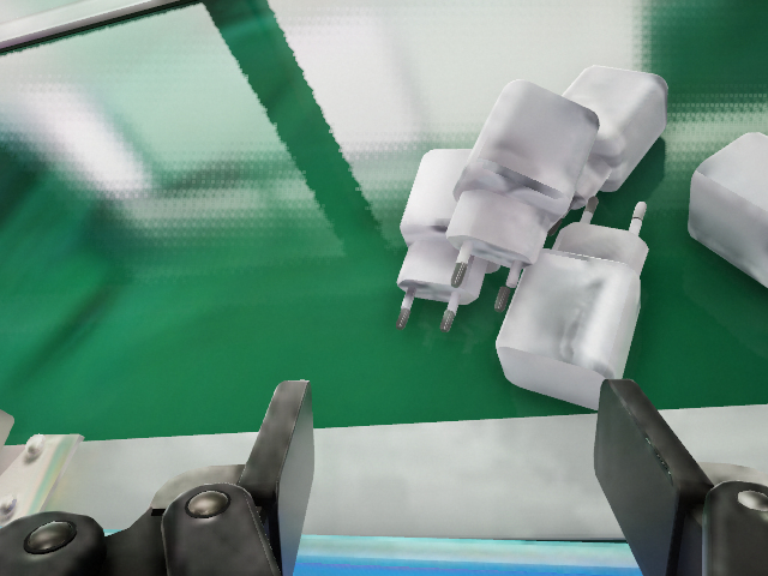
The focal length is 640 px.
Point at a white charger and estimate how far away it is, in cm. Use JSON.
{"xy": [552, 150], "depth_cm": 22.3}
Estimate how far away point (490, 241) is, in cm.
21.7
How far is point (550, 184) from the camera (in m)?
0.218
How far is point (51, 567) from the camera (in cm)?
7.3
